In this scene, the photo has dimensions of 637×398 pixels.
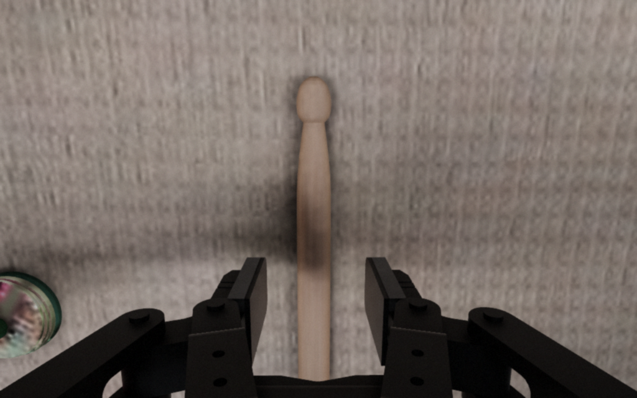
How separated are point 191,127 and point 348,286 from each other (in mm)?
99

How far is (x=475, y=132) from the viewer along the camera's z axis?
0.177 metres

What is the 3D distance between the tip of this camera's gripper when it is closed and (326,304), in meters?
0.034

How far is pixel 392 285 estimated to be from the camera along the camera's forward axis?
12.9 cm

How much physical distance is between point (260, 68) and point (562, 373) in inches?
5.64

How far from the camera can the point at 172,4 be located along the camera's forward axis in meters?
0.164

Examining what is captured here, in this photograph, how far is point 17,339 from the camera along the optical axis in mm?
183

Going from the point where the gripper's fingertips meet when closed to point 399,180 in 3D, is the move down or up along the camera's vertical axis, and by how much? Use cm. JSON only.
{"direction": "up", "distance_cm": 4.1}

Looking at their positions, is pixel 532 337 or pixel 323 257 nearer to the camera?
pixel 532 337

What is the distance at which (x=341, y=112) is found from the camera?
0.573ft

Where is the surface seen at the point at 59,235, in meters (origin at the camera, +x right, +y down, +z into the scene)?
(-0.115, 0.016, 0.185)

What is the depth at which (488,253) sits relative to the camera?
7.51 inches

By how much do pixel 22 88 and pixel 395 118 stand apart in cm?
15.4

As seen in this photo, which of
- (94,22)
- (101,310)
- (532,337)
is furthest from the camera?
(101,310)

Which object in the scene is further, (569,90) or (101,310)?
(101,310)

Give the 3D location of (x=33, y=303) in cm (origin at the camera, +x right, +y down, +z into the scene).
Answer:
(-12.2, 4.5, 17.9)

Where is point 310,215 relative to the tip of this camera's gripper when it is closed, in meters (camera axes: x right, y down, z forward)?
(-0.002, -0.026, 0.018)

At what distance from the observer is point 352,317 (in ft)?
0.647

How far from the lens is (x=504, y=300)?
0.644 feet

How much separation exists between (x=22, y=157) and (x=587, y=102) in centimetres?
24.0

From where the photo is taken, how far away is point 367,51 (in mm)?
169

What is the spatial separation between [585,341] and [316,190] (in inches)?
5.98

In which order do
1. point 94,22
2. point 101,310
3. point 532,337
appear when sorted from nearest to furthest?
point 532,337 < point 94,22 < point 101,310

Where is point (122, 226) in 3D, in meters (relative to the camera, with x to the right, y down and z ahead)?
(-0.088, 0.012, 0.186)

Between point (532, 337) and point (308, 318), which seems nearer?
point (532, 337)

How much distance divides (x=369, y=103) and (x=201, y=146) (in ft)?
0.240

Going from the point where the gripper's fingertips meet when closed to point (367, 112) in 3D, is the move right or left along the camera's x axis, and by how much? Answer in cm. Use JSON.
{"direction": "right", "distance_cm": 2.1}
